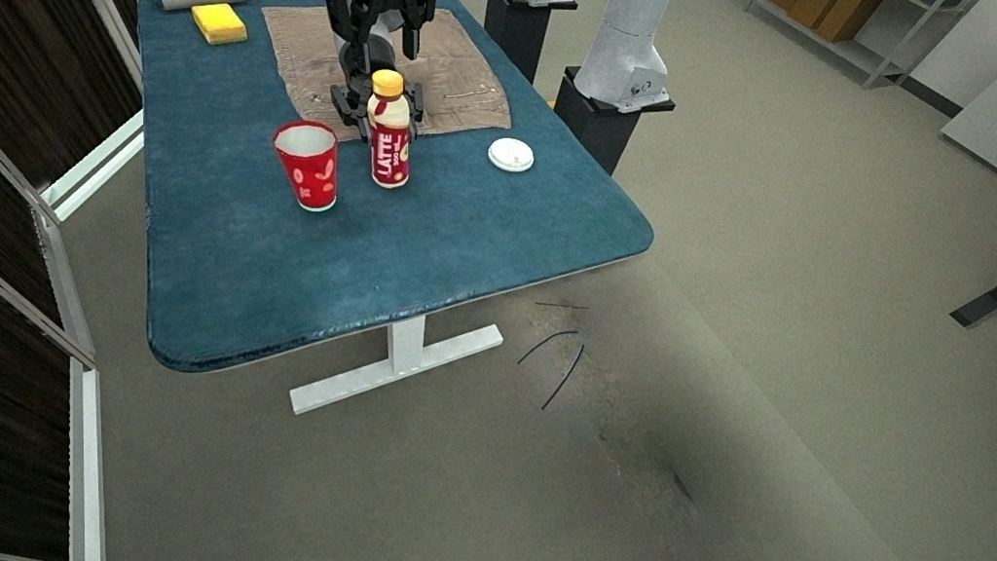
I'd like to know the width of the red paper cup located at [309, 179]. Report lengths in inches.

2.8 inches

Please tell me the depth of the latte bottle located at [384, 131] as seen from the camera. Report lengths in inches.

23.9 inches

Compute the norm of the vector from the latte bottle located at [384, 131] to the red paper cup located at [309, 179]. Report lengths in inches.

4.7 inches

